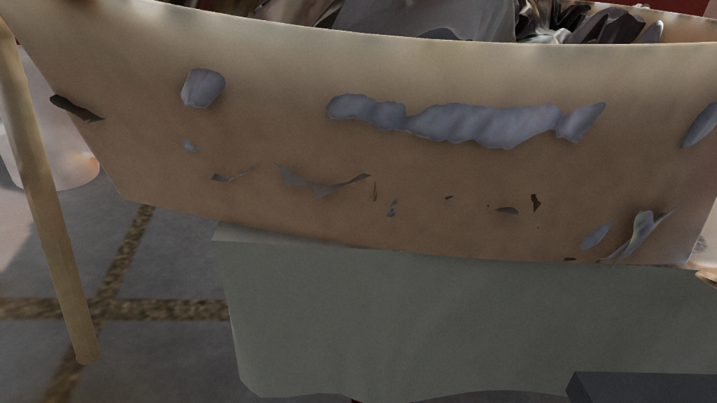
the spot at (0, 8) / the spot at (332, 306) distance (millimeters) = 221
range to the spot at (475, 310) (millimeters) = 285
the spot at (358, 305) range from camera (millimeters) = 275
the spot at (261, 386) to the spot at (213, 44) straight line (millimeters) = 243
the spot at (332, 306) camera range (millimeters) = 277
